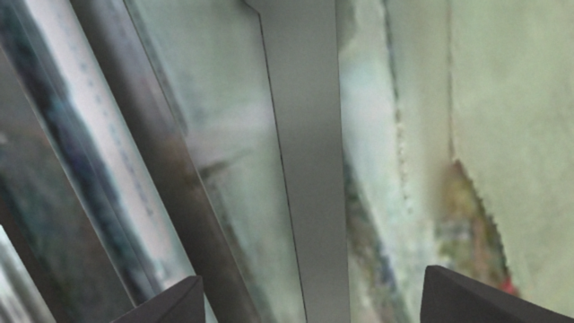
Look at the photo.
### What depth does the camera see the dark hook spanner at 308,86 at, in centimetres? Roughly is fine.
18

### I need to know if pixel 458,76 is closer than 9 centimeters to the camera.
no

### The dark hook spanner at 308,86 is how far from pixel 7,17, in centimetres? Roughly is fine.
10

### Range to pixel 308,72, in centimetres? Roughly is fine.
18

